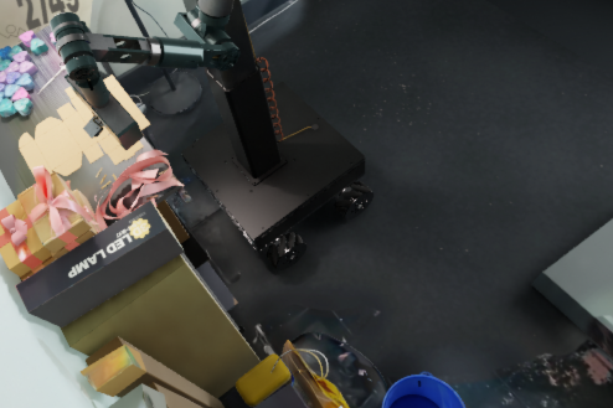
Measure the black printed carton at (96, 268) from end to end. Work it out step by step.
True size ≈ 30.4 cm
Edge pixels: (27, 312), (168, 225)
Size in pixels = √((168 − 27)² + (312 − 225)²) = 166 px
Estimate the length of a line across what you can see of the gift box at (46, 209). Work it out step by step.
True size ≈ 9.2 cm
Edge pixels: (31, 222), (70, 191)
Size in pixels = √((70 − 31)² + (222 − 191)²) = 50 px
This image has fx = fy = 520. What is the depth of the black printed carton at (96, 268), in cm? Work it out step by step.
Distance from the camera = focal length × true size ÷ size in pixels = 520 × 30.4 ÷ 166 = 95.2 cm
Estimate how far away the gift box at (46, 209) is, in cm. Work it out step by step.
Distance from the camera = focal length × true size ÷ size in pixels = 520 × 9.2 ÷ 50 = 95.7 cm
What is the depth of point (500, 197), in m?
2.125
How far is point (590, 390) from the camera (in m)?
1.749
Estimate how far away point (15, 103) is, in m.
1.302
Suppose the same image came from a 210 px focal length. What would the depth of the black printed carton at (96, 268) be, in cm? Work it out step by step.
Distance from the camera = focal length × true size ÷ size in pixels = 210 × 30.4 ÷ 166 = 38.5 cm
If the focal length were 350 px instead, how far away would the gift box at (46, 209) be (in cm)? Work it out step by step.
Distance from the camera = focal length × true size ÷ size in pixels = 350 × 9.2 ÷ 50 = 64.4 cm
